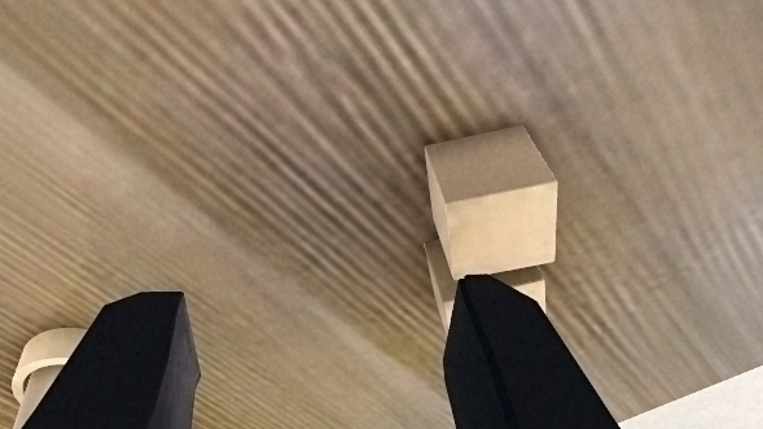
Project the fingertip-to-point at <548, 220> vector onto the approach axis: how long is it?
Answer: 5.0cm
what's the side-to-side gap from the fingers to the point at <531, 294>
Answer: Right 6.6cm
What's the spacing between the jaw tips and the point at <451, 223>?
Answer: 6.4cm
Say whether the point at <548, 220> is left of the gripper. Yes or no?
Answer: No
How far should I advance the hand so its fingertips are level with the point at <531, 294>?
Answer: 5.0cm
